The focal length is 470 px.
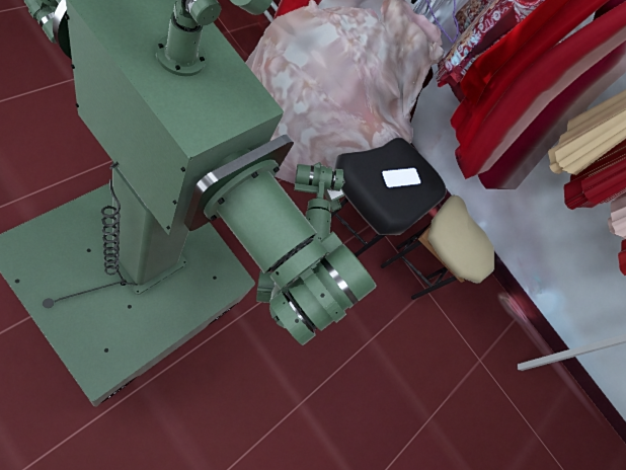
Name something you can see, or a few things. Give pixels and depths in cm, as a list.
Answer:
- seat cushion (470, 257): 177.4 cm
- black stool (404, 204): 174.1 cm
- phone (405, 176): 178.0 cm
- dark red garment (523, 110): 143.4 cm

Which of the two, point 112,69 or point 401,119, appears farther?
point 401,119

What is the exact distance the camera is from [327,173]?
45.31 inches

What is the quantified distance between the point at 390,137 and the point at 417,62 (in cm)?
30.7

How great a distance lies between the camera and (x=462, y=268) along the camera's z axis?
1.758m

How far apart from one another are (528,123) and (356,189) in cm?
61.5

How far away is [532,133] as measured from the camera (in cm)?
157.7

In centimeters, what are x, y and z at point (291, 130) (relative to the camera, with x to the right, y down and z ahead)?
(-8.7, -42.1, 186.7)

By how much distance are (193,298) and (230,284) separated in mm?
124

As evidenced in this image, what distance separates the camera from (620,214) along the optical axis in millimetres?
1342

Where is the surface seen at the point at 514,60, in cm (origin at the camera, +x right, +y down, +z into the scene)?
(59.0, -51.3, 134.5)

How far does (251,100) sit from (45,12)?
712 mm

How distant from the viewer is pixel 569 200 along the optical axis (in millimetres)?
1439

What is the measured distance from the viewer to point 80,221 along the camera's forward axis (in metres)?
1.436

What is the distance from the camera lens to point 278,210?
0.715 m

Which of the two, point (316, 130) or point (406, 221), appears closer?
point (406, 221)

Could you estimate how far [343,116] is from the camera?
178.5 cm

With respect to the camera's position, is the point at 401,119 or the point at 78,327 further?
the point at 401,119
